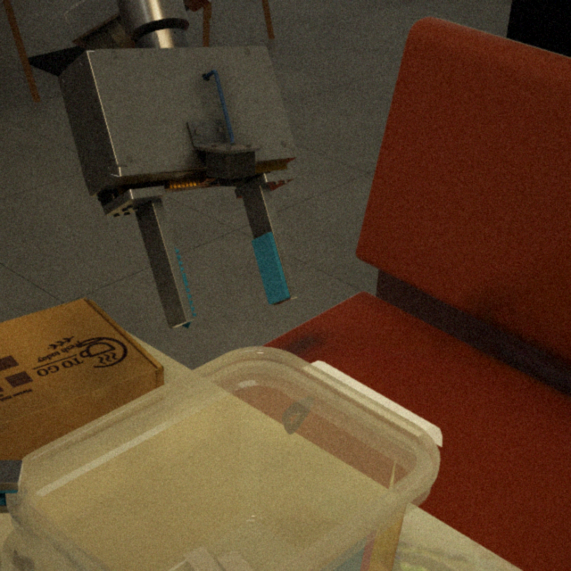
Please compute the straight-line distance between the surface at (68, 314) and the surface at (133, 355). Roughly is fine.
Answer:
about 10cm
In this picture, how far from the camera is the surface at (56, 315)? Roughly is fine.
Answer:
about 103cm
Depth of the surface at (17, 331) from the viewer? Roughly is fine.
Answer:
about 100cm
